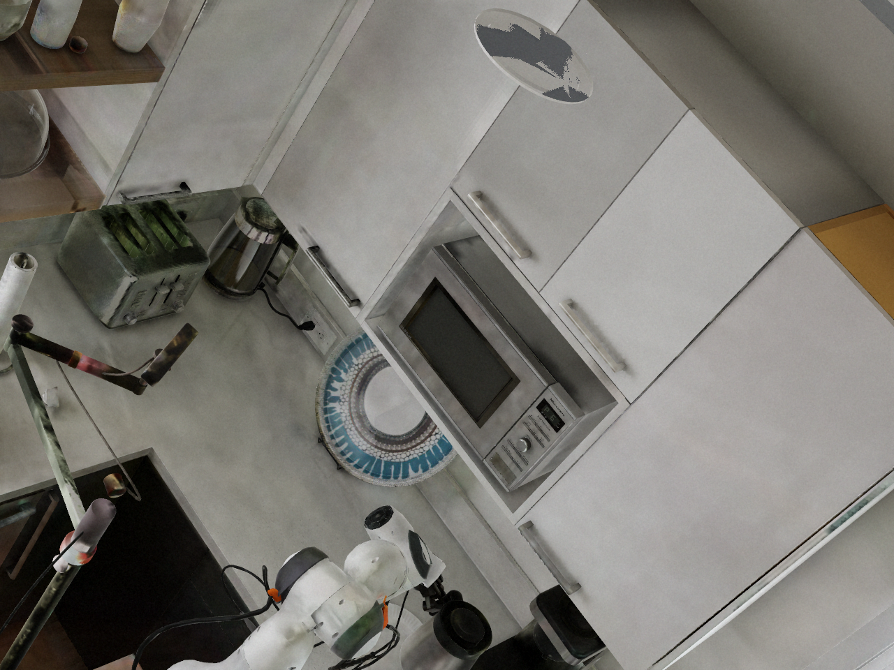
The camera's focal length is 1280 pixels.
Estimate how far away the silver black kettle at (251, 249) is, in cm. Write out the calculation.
Real size ≈ 20.6 cm
Edge pixels: (220, 230), (287, 272)
Size in pixels = sqrt((287 - 220)^2 + (272 - 230)^2) = 79 px
Depth = focal length * real size / size in pixels = 1280 * 20.6 / 79 = 333.8 cm
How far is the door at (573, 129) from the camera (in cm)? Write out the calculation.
Real size ≈ 46.9 cm
Edge pixels: (488, 231), (640, 50)
Size in pixels = sqrt((640 - 488)^2 + (231 - 50)^2) = 236 px
Depth = focal length * real size / size in pixels = 1280 * 46.9 / 236 = 254.4 cm
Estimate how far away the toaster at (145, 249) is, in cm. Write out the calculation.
Real size ≈ 31.3 cm
Edge pixels: (81, 295), (184, 222)
Size in pixels = sqrt((184 - 81)^2 + (295 - 222)^2) = 126 px
Depth = focal length * real size / size in pixels = 1280 * 31.3 / 126 = 318.0 cm
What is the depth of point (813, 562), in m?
2.668
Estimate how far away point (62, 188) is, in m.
2.608
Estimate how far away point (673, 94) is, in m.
2.245
